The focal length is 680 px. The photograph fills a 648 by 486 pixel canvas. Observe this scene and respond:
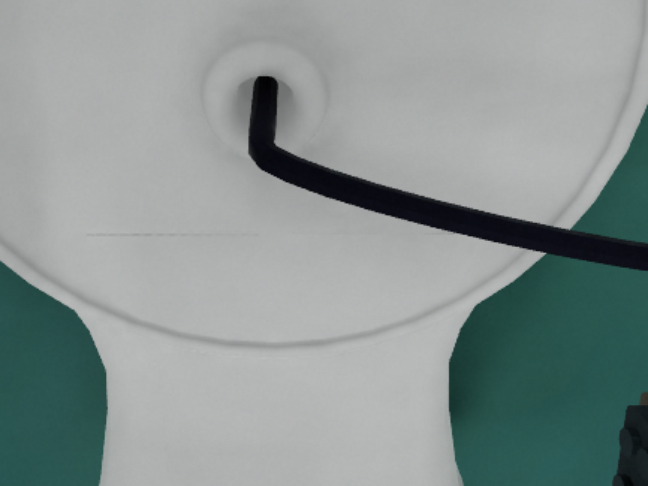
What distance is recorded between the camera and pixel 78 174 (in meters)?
0.090

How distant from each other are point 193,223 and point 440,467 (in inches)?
2.61

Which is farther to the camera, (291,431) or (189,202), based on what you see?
(291,431)

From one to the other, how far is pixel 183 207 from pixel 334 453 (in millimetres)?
55

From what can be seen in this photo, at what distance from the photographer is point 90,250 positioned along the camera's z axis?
97 millimetres

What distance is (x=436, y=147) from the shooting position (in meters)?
0.089

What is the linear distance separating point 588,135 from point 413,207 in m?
0.032

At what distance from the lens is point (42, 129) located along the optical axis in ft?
0.280

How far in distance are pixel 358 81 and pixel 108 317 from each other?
0.053m

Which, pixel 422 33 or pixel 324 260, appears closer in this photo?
pixel 422 33

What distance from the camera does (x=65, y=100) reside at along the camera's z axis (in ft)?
0.273

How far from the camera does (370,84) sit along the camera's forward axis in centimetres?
8.3

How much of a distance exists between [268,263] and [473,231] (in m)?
0.037

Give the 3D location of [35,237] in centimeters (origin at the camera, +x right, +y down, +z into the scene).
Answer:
(-4.1, -0.1, 9.6)

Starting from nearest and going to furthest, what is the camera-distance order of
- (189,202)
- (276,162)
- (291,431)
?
(276,162), (189,202), (291,431)

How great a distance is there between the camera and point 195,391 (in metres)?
0.116

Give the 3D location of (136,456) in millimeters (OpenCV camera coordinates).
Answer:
(-33, 38, 121)

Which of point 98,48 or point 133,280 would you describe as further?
point 133,280

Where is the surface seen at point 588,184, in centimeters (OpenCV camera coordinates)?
(3.5, -0.8, 9.2)

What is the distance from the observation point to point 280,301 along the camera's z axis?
10.4 centimetres

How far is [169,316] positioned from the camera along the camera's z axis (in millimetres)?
106

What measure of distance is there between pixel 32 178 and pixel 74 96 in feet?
0.047

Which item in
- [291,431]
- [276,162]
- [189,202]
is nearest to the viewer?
[276,162]
